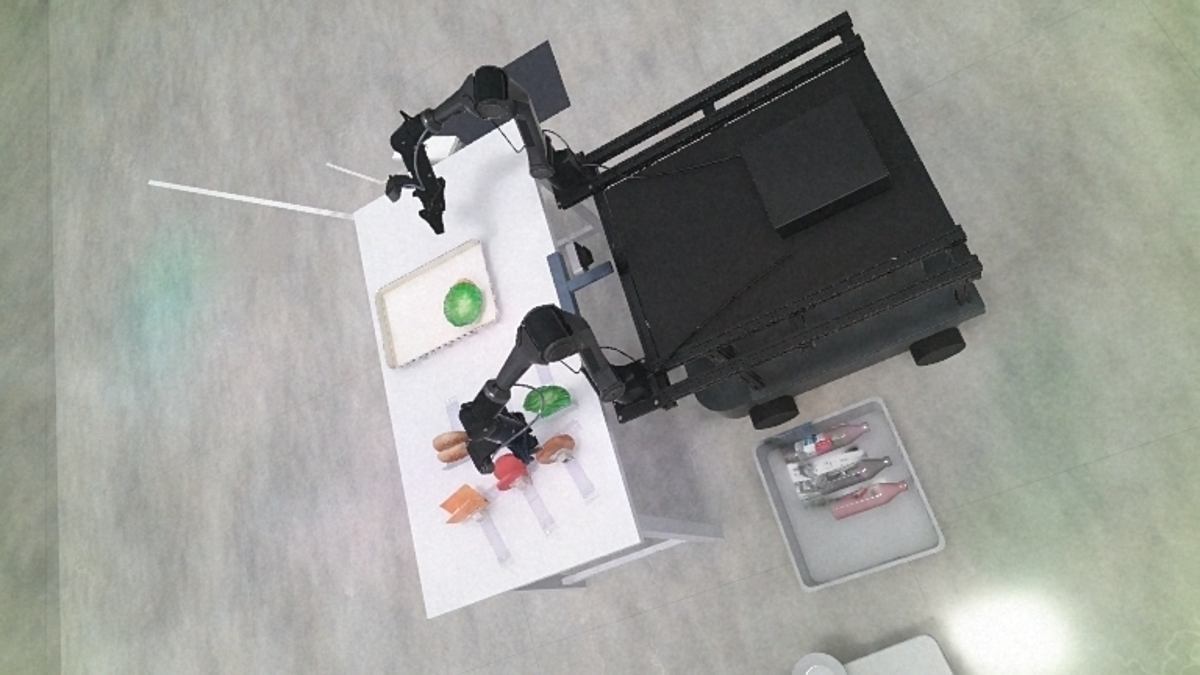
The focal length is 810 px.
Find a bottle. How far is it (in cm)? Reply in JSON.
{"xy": [883, 489], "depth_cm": 223.1}
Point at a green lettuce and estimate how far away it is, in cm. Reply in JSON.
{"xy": [463, 297], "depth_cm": 212.8}
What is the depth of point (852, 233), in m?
1.767
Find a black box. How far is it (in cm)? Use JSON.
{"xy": [816, 157], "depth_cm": 177.3}
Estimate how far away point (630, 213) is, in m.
2.029
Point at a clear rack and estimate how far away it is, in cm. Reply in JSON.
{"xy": [499, 542], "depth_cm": 192.2}
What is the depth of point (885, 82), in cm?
258.5
